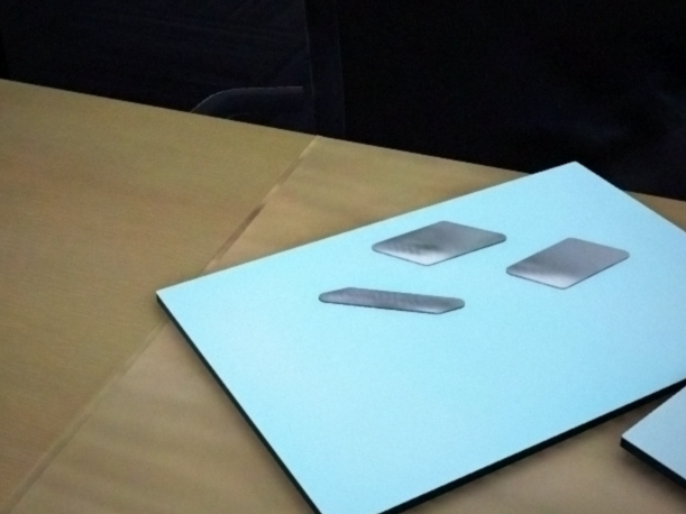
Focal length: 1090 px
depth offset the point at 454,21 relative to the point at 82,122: 14.9cm
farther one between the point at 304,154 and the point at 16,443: The point at 304,154
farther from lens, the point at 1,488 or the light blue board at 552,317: The light blue board at 552,317
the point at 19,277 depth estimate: 63.0cm
